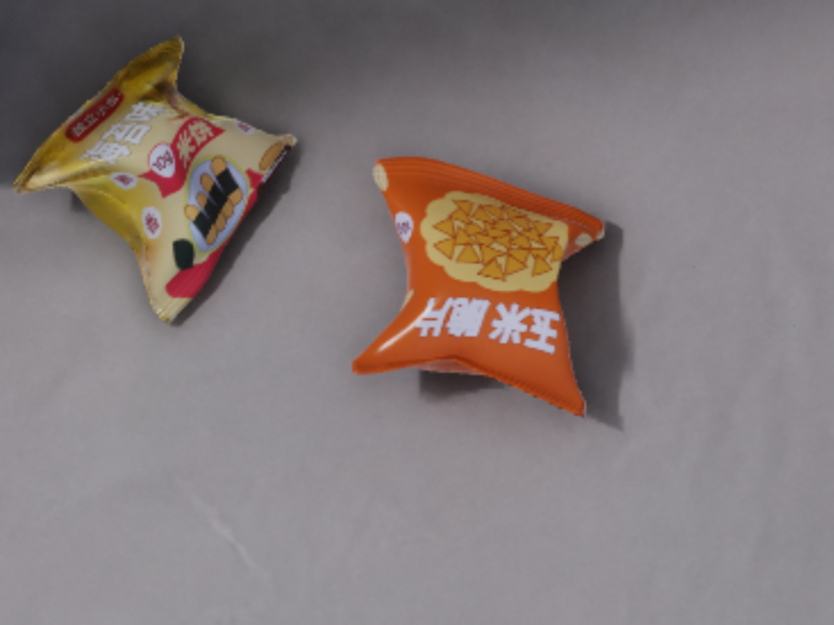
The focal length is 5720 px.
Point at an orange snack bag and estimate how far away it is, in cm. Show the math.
Pixel: (510, 303)
Opposite edges: (470, 374), (491, 177)
Size in pixels = √((491 − 470)² + (374 − 177)²) = 198 px
Actual size ≈ 7.6 cm
Distance = focal length × actual size / size in pixels = 5720 × 7.6 / 198 = 219.6 cm
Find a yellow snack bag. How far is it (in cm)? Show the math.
Pixel: (164, 212)
Opposite edges: (86, 104), (233, 233)
Size in pixels = √((233 − 86)² + (233 − 104)²) = 196 px
Actual size ≈ 7.3 cm
Distance = focal length × actual size / size in pixels = 5720 × 7.3 / 196 = 213.0 cm
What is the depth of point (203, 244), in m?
2.132
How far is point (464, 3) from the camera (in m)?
2.185
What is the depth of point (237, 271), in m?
2.149
